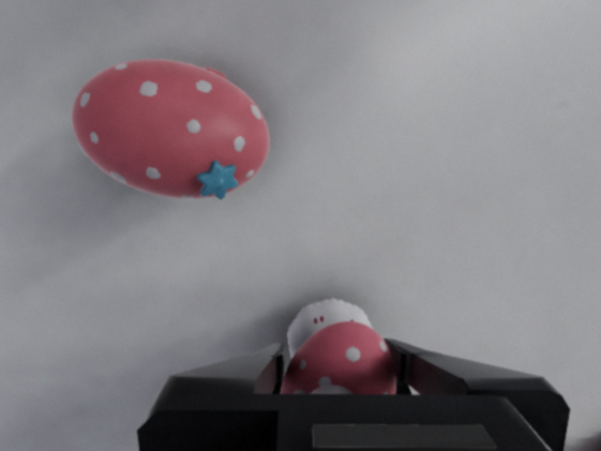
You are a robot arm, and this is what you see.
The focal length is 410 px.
- how far away is pixel (318,222) from the camera in this shot
(Unit: centimetres)
- About 16.7 cm
- For this image, is the camera closer to pixel (396,205) or not, when compared with pixel (329,446)?
- No
- Judging from the image, how far is pixel (545,133) from pixel (116,222), in centimetres?
- About 17.1 cm
